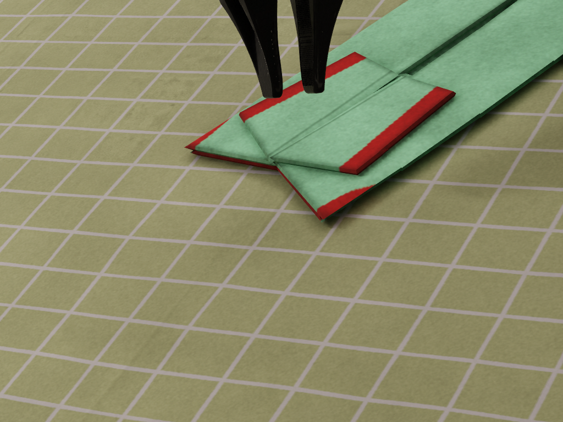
nearest pick (the point at 489,143, the point at 440,407): The point at 440,407
the point at 453,336 camera range: 96.8 cm
the point at 116,226 camera distance: 116.3 cm
distance camera to the point at 354,128: 114.8 cm
